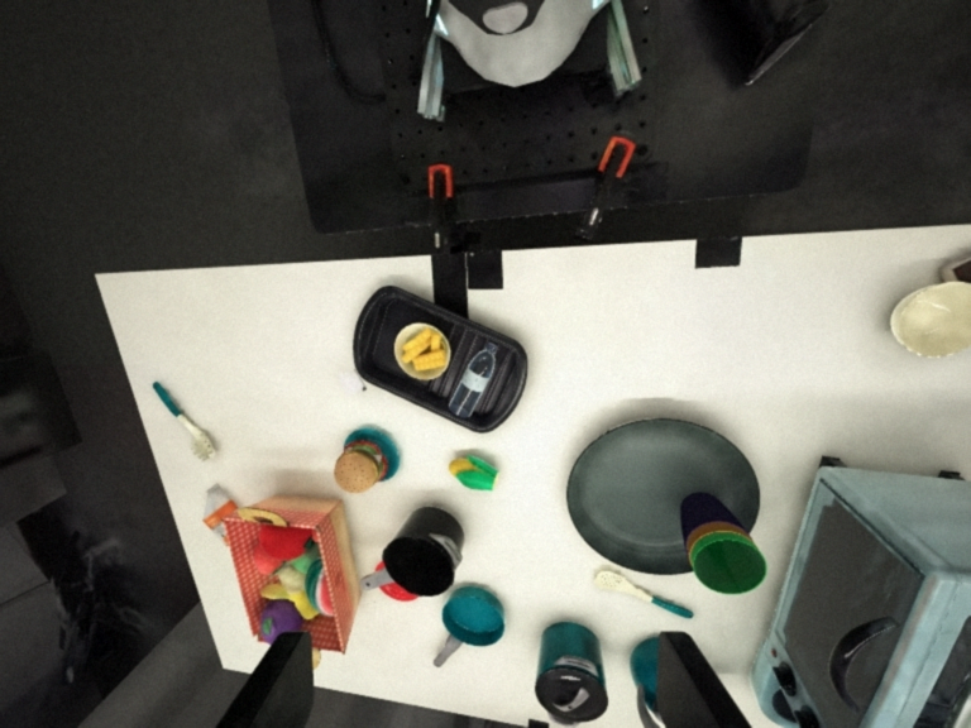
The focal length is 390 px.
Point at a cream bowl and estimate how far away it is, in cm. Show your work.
Location: (926, 329)
Edges: (931, 285), (931, 357)
Size in the image = 357 - 285 = 72 px
Physical size ~ 8.0 cm
Distance from the camera = focal length * physical size / size in the image = 390 * 8.0 / 72 = 43.3 cm
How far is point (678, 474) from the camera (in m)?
0.56
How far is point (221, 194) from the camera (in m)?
1.43
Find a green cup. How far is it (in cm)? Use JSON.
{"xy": [726, 563], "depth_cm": 50.8}
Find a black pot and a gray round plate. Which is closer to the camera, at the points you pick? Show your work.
Black pot: at (416, 555), depth ~ 68.4 cm
Gray round plate: at (641, 530), depth ~ 60.1 cm
Compare the depths: 60.1 < 68.4
Closer to the camera: gray round plate
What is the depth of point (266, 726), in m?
0.08
